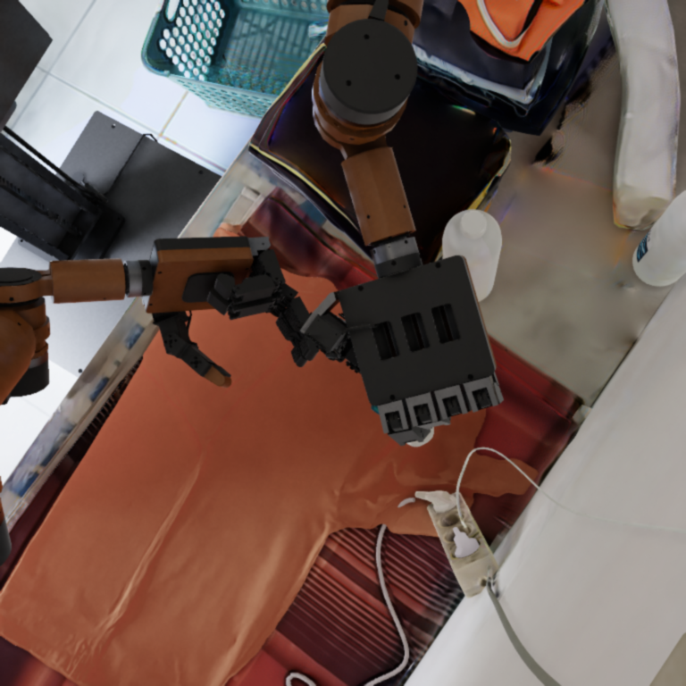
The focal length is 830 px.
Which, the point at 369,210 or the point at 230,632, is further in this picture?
the point at 230,632

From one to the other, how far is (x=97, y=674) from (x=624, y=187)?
1057mm

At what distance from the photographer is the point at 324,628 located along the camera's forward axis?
3.923 feet

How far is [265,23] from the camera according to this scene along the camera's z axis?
7.527ft

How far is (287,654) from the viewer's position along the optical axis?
1.197 metres

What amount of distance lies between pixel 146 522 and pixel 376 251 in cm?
67.2

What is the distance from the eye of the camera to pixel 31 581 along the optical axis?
1259mm

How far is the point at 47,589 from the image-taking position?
4.115ft

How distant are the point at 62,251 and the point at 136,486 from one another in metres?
0.717

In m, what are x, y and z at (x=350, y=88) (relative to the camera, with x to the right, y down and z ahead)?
(0.006, -0.205, 0.669)

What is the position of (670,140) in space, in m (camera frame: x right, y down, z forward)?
(0.474, -0.293, 1.198)

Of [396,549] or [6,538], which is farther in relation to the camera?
[396,549]

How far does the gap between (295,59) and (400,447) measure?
141.8 centimetres

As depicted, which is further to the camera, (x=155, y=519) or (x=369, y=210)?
(x=155, y=519)

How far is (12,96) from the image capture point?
101.5 cm

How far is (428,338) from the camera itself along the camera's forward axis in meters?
0.786

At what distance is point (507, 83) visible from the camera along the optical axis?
1.140 meters
